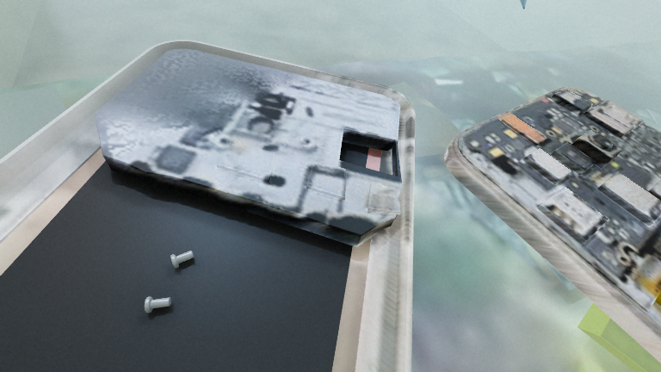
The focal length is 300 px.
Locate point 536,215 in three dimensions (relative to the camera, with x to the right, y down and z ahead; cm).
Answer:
(4.7, 0.7, 6.8)

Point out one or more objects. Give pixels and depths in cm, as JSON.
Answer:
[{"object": "loose screw", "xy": [163, 301], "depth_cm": 4.9}, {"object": "grey phone component", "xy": [295, 176], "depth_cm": 6.5}]

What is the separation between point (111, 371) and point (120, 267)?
0.017 metres

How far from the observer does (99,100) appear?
2.88 inches

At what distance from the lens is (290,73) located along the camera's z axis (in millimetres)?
92

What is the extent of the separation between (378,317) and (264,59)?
80 mm

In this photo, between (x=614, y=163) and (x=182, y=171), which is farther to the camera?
(x=614, y=163)

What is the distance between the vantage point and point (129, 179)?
6.5 cm

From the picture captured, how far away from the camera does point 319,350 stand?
0.049 m

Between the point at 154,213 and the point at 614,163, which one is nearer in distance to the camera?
the point at 154,213

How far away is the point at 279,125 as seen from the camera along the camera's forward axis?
0.076 meters

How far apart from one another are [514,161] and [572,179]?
1.5 centimetres

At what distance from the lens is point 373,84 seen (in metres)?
0.092

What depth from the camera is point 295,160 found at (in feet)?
0.225

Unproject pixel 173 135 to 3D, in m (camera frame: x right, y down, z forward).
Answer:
(-0.036, -0.011, 0.068)

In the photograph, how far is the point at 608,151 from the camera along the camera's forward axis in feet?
0.268

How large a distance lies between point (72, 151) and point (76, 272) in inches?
1.20
